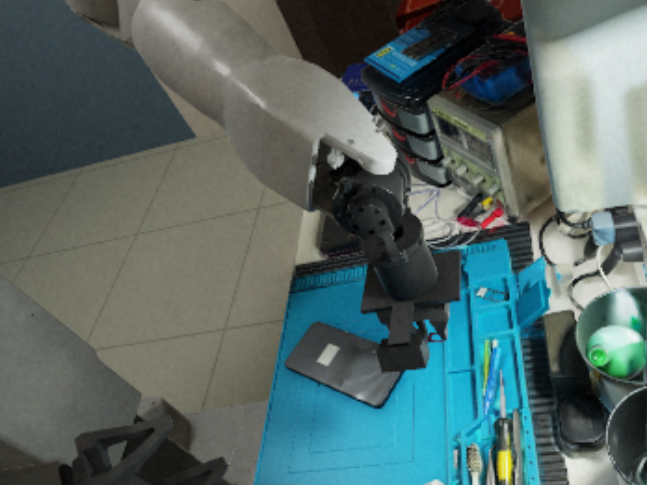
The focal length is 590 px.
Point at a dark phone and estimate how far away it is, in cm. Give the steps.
Position in the image: (348, 361)
Opposite edges: (334, 390), (358, 336)
Span in pixels = sqrt((358 - 334)^2 + (390 - 336)^2) = 59 px
Actual span ≈ 7.5 cm
Depth = focal length * actual span / span in pixels = 590 * 7.5 / 59 = 75.0 cm
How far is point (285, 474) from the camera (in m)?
0.66
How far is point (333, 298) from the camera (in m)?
0.81
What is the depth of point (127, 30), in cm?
62.6
